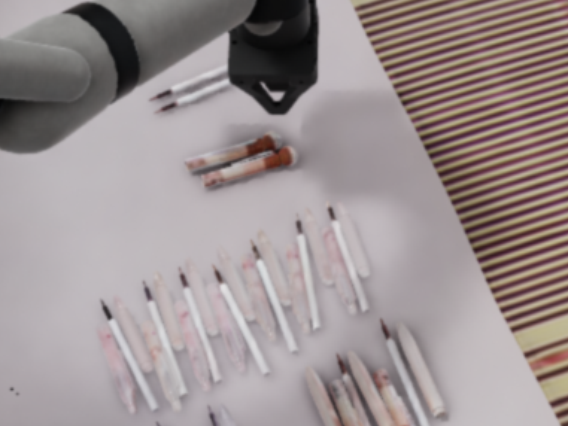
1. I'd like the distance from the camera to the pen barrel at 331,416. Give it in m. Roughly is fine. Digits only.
1.4
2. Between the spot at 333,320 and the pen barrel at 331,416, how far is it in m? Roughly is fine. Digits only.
0.1
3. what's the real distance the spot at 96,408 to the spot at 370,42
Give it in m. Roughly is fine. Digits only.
0.4
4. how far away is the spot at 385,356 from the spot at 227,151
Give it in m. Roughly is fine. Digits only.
0.2
